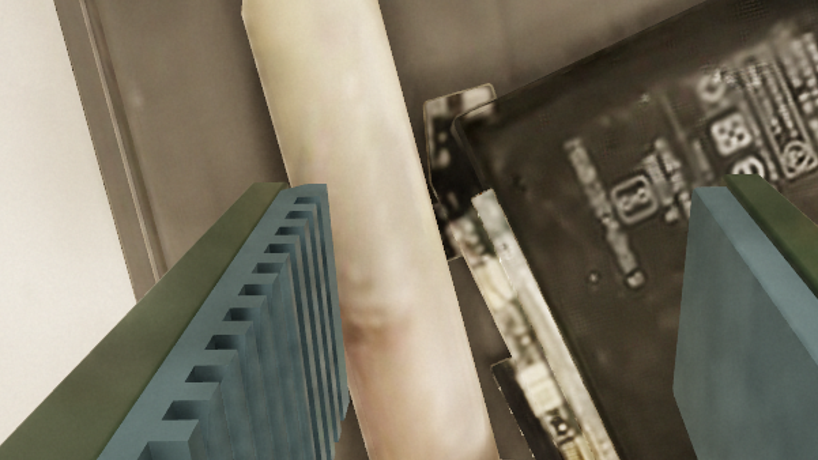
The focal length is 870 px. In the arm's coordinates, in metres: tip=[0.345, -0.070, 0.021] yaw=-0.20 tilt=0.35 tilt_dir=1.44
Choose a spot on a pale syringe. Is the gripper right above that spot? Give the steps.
Pale syringe: at (365, 158)
Spot straight below the gripper: (507, 278)
Error right in the image ≈ -0.017 m
Error up in the image ≈ 0.016 m
Image right, in the arm's axes = (cos(yaw), sin(yaw)) = (cos(-0.20), sin(-0.20)) = (0.980, -0.199)
Image up, in the arm's axes = (-sin(yaw), cos(yaw)) = (0.199, 0.980)
Move = error right × image right + error up × image up = -0.017 × (0.980, -0.199) + 0.016 × (0.199, 0.980) = (-0.013, 0.019) m
New position = tip + move = (0.345, -0.070) + (-0.013, 0.019) = (0.332, -0.051) m
Length of the move = √((-0.013)² + 0.019²) = 0.023 m
Lined up (within 0.02 m)? 0.023 ≥ 0.02, so no
